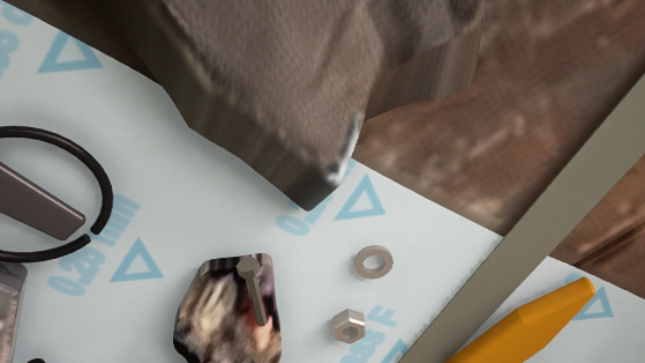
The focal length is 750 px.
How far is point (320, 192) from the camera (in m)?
0.233
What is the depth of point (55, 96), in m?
0.229
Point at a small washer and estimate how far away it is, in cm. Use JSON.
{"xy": [368, 274], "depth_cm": 27.6}
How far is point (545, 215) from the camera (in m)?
0.273
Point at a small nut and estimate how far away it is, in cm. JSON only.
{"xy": [350, 333], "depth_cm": 29.1}
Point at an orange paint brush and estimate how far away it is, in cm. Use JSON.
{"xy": [507, 345], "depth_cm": 29.1}
